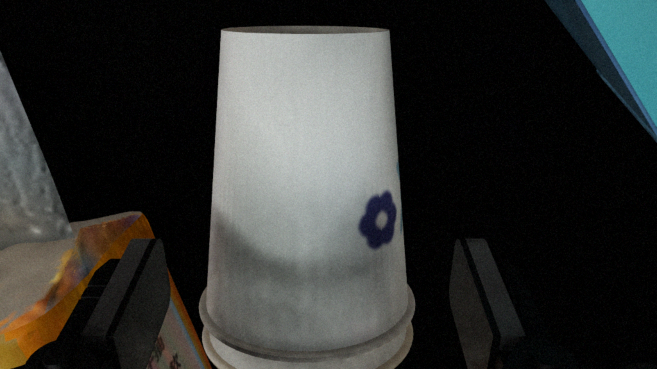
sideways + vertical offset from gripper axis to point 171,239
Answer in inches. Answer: Shift 2.3 inches to the left and 1.6 inches down.
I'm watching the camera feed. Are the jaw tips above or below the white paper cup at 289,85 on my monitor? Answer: The jaw tips appear below the white paper cup at 289,85 in the photo.
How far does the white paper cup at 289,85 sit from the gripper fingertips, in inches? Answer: About 1.9 inches.
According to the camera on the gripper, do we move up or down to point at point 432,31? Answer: In the picture, up.
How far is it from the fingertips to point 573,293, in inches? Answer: 5.3 inches.
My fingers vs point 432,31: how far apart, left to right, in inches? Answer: Estimate: 1.6 inches to the right.
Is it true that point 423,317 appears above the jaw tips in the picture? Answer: No.
